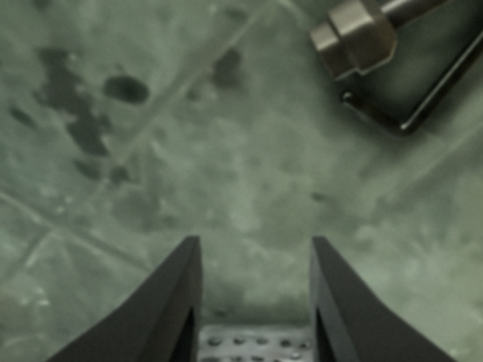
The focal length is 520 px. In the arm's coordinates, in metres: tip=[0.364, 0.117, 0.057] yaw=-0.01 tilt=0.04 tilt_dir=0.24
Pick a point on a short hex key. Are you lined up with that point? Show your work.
Short hex key: at (442, 85)
Spot straight below the gripper: (250, 128)
Error right in the picture ~ 0.057 m
Error up in the picture ~ 0.019 m
Picture right, in the arm's axes = (cos(yaw), sin(yaw)) = (cos(-0.01), sin(-0.01)) = (1.000, -0.010)
Picture up, in the arm's axes = (-sin(yaw), cos(yaw)) = (0.010, 1.000)
Move = error right * picture right + error up * picture up = 0.057 * (1.000, -0.010) + 0.019 * (0.010, 1.000) = (0.057, 0.018) m
Target = tip + move = (0.364, 0.117) + (0.057, 0.018) = (0.421, 0.135) m
Distance to move = sqrt(0.057**2 + 0.018**2) = 0.060 m
Lined up (within 0.02 m)? 0.060 >= 0.02, so no
